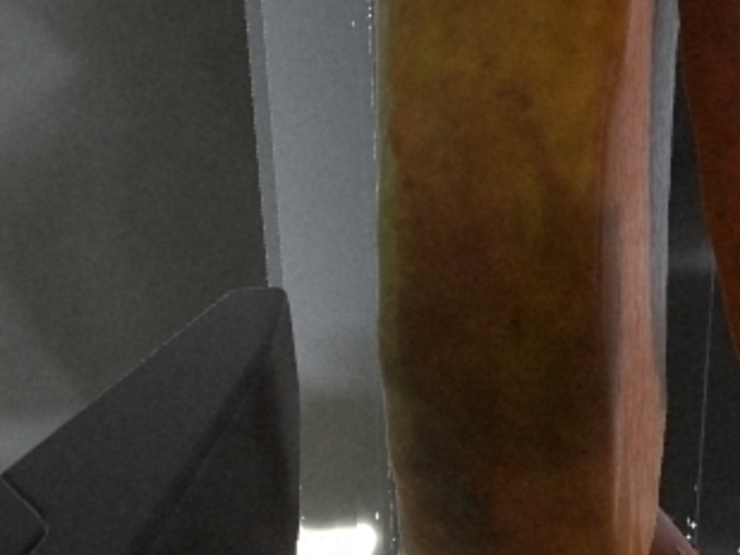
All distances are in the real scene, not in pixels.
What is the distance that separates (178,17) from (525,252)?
8.3cm

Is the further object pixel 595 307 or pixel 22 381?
pixel 22 381

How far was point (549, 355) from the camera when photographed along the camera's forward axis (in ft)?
0.355

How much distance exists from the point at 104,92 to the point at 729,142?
0.073 meters

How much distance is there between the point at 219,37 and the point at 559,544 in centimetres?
8.5

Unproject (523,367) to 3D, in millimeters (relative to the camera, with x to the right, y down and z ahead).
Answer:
(11, 7, 109)

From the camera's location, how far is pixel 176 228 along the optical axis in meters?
0.187

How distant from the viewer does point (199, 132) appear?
0.183 metres

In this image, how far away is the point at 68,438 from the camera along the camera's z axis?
0.083 meters

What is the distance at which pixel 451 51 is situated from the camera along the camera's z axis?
0.106 meters

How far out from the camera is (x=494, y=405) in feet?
0.364

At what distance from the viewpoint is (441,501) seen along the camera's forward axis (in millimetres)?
119

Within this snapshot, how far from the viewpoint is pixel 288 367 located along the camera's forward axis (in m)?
0.107

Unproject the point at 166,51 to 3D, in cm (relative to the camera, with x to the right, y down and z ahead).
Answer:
(-2.4, -2.7, 17.7)

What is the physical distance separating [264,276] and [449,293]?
88mm

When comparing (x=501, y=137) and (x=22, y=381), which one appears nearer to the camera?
(x=501, y=137)

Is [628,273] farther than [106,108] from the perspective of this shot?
No
